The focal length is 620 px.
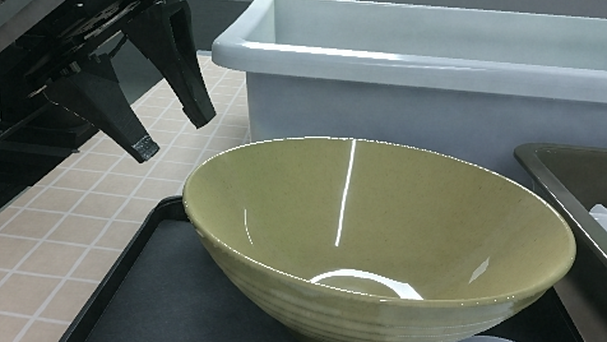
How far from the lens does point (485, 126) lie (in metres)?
0.51

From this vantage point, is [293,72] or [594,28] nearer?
[293,72]

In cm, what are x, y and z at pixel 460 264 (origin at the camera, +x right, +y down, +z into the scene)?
(9.9, 6.0, 40.8)

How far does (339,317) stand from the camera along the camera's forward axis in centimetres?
28.2

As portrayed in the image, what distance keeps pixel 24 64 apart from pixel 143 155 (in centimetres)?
9.0

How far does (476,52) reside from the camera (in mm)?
831

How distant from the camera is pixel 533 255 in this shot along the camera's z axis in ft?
1.20

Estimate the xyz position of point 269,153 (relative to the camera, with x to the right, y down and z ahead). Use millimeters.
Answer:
(-25, -12, 445)

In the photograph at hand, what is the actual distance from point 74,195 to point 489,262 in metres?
0.34

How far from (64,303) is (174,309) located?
7.1 centimetres

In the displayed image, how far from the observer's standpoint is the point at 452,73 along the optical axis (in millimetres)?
466

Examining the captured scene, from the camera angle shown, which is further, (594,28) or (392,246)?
(594,28)

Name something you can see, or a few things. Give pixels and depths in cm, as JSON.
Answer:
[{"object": "large yellow bowl", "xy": [351, 226], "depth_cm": 45.0}]

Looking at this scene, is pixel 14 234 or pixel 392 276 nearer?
pixel 392 276

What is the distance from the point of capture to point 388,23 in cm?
82.3

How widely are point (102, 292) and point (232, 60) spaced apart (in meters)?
0.20

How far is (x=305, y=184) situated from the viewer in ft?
1.49

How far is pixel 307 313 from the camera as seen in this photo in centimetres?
29.1
